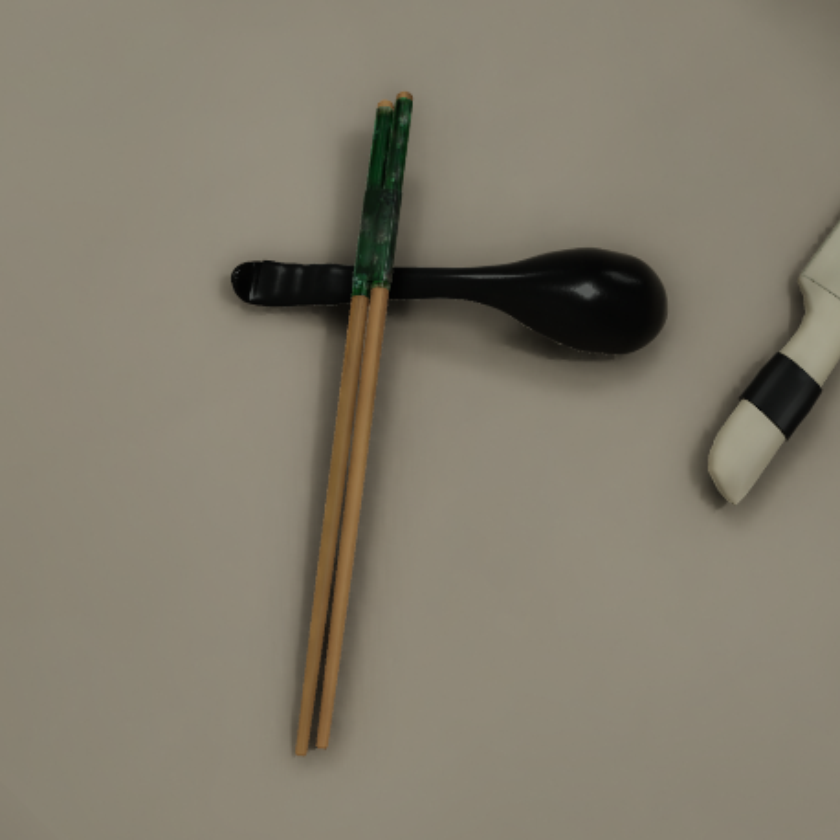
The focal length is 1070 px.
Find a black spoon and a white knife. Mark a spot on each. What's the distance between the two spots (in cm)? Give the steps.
Black spoon: pixel (622, 292), depth ~ 38.2 cm
White knife: pixel (740, 442), depth ~ 37.9 cm
Difference across the image ~ 6.7 cm
Depth difference = 38.2 - 37.9 = 0.3 cm
Total distance = sqrt(difference across the image**2 + depth difference**2) = sqrt(6.7**2 + 0.3**2) = 6.7 cm
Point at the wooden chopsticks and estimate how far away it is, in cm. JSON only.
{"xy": [386, 171], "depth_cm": 39.6}
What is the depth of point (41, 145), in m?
0.42
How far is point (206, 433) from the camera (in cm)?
39.1
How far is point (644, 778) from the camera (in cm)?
36.2
